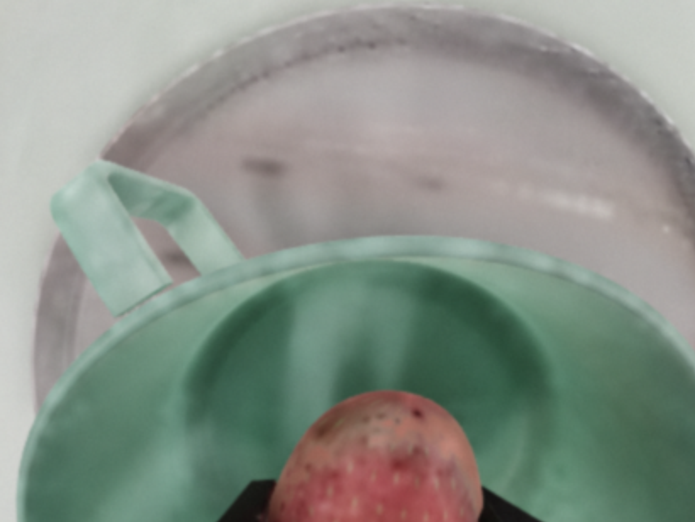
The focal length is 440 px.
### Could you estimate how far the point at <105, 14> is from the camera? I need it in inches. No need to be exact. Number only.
5

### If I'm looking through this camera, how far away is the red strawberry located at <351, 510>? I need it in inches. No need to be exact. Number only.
3

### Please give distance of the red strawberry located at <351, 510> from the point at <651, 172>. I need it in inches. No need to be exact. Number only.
6

